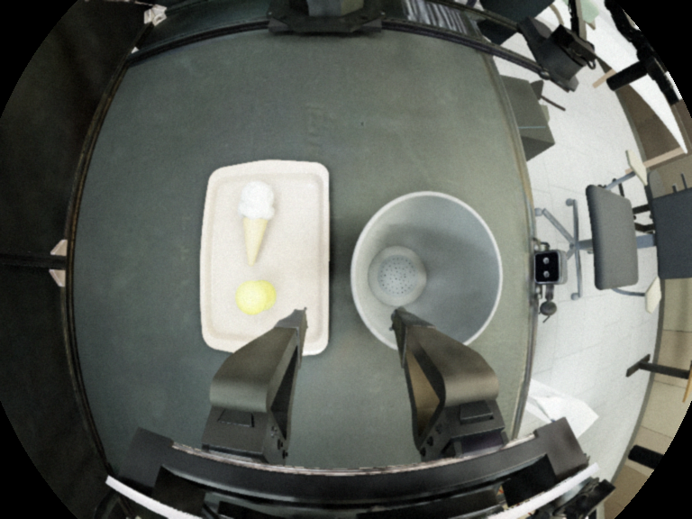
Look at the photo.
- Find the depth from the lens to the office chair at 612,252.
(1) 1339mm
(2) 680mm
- (2)
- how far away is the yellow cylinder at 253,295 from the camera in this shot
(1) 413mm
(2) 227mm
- (2)
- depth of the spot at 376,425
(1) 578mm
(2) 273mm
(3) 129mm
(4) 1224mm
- (2)
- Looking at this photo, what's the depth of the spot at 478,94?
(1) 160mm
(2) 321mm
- (2)
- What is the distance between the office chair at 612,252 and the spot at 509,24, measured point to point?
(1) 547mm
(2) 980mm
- (2)
